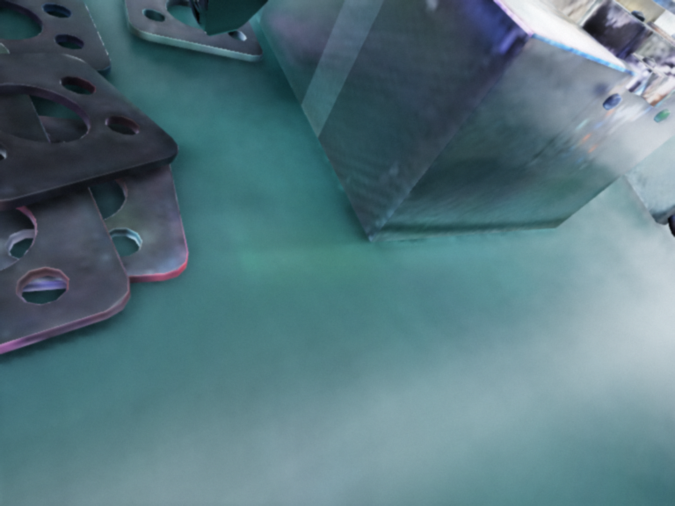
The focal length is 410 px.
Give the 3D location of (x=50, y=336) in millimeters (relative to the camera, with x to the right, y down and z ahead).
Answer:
(-60, 17, 85)

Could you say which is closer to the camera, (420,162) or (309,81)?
(420,162)

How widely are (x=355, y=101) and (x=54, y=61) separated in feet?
0.321

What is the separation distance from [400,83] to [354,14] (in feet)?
0.129

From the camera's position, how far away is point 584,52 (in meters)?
0.107

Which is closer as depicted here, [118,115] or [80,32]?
[118,115]

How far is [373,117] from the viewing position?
0.477 feet

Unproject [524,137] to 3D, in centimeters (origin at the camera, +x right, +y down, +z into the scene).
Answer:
(6.0, -3.7, 13.1)

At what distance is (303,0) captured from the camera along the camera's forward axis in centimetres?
17.9

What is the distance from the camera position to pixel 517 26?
9.8 centimetres

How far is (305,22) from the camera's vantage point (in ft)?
0.587

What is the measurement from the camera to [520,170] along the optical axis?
15.0 cm

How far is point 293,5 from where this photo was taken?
0.613 feet

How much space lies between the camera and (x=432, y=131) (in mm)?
122

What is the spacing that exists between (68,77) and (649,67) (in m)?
0.179

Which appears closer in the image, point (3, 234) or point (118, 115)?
point (3, 234)

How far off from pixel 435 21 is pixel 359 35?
0.126ft

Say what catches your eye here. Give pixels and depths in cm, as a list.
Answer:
- dark grey plate (40,71): 11.8 cm
